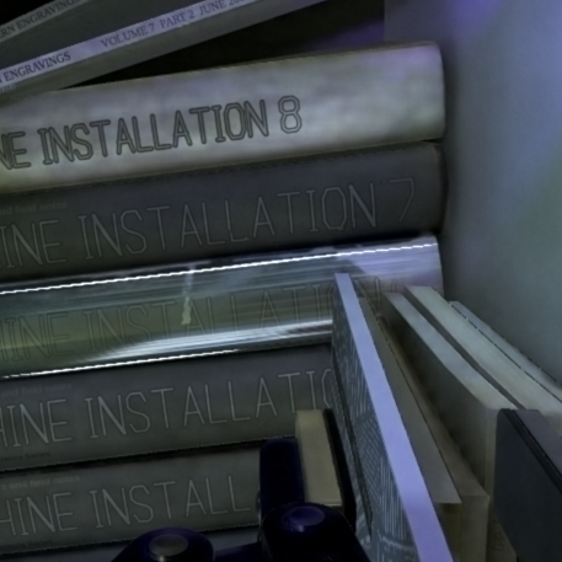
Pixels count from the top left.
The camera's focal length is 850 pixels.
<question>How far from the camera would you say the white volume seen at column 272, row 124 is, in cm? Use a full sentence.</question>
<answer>The white volume seen at column 272, row 124 is at a depth of 35.8 centimeters.</answer>
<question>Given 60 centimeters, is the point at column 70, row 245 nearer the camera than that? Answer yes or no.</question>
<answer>Yes</answer>
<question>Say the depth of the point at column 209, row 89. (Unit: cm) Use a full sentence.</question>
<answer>From the lens, the point at column 209, row 89 is about 35.6 centimeters away.</answer>
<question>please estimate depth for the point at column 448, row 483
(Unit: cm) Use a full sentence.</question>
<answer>The estimated depth of the point at column 448, row 483 from the camera is 18.8 centimeters.</answer>
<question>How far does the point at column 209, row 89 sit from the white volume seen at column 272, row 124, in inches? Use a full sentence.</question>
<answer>The distance from the white volume seen at column 272, row 124 to the point at column 209, row 89 is 1.2 inches.</answer>
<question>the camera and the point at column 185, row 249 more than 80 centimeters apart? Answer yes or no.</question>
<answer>No</answer>
